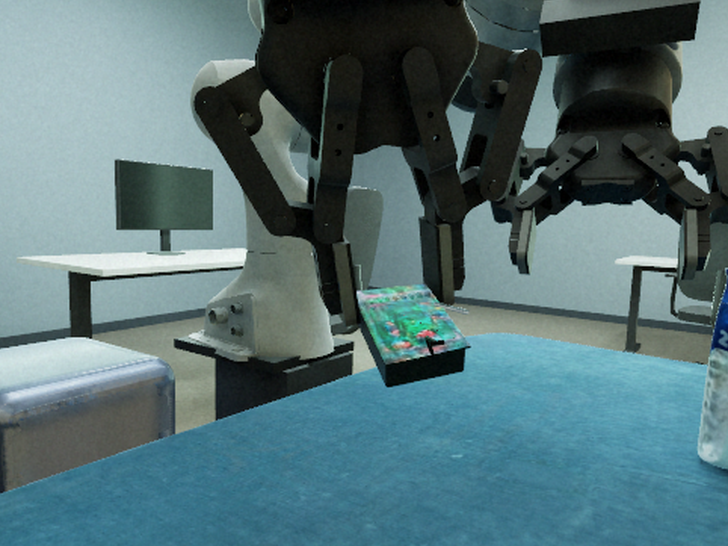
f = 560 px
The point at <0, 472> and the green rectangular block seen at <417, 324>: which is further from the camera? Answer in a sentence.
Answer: The point at <0, 472> is further away.
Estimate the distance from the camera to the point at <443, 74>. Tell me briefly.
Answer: 8.4 in from the camera.
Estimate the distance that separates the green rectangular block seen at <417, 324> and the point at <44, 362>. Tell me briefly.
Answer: Best guess: 21.3 in.
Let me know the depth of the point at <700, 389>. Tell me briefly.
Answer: About 27.2 in from the camera.
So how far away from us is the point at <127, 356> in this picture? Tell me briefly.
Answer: Roughly 25.5 in from the viewpoint.
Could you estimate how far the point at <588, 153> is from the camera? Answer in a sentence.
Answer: Its depth is about 14.5 in.
